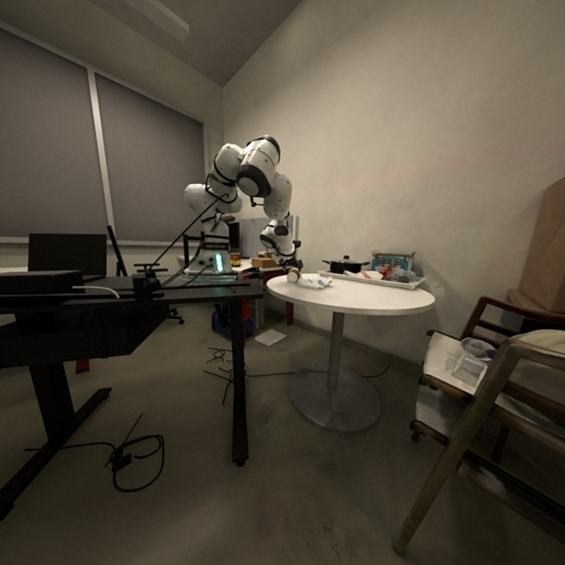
Pixel (156, 442) from the white tray seen at (348, 277), distance? ~1413 mm
Give the 3D distance separating the clear food tub seen at (465, 372) and the wooden chair seen at (535, 491). ~254 mm
If you stretched a string from the clear container seen at (469, 346) straight to pixel (367, 453), how long would it be? ~706 mm
Calculate the distance from pixel (328, 258) to pixel (237, 291). ~1367 mm
How far is the wooden chair seen at (535, 491) from me, looking through this camera? ~440 mm
